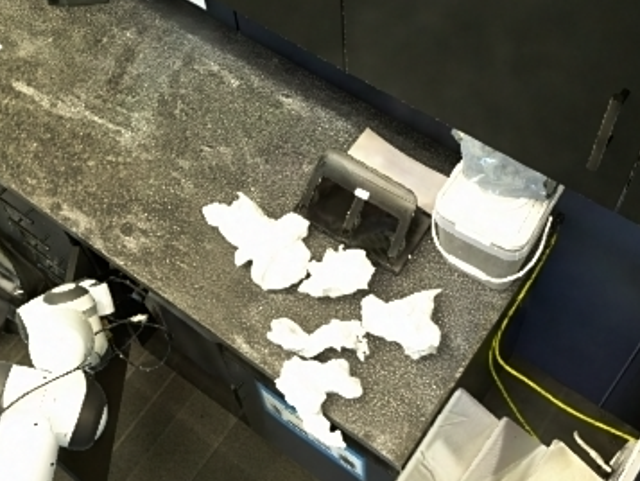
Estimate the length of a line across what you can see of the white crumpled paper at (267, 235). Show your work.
Real size: about 23.4 cm
Edge pixels: (238, 192), (298, 281)
Size in pixels = sqrt((298 - 238)^2 + (281 - 192)^2) = 107 px
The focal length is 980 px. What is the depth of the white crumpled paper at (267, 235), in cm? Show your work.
Distance from the camera = focal length * real size / size in pixels = 980 * 23.4 / 107 = 214.3 cm
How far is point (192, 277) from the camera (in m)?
2.06
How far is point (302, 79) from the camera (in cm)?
230.4
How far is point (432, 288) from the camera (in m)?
2.00
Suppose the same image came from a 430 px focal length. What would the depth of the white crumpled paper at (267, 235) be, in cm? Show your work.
Distance from the camera = focal length * real size / size in pixels = 430 * 23.4 / 107 = 94.0 cm
